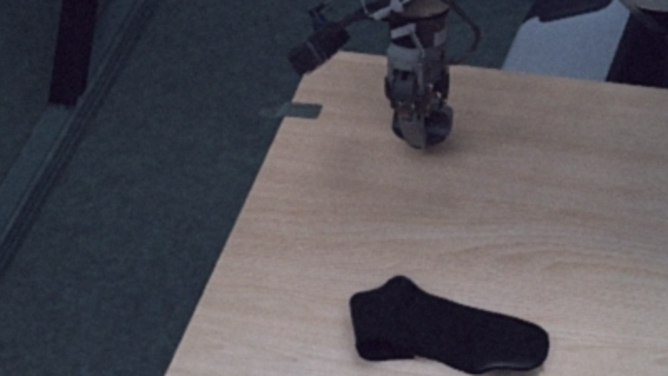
Comparing the surface at x=374, y=226 with the surface at x=117, y=67, the object at greater depth is the surface at x=117, y=67.
From where the picture was taken, the surface at x=637, y=331 is about 268 cm away.
The distance between the lens and the black sock seen at x=423, y=326 is 271 cm.
In camera coordinates, the surface at x=212, y=60 has a depth of 401 cm.
The scene depth at the surface at x=62, y=274 is 376 cm.
By my estimate, the surface at x=131, y=166 is 389 cm from the camera.
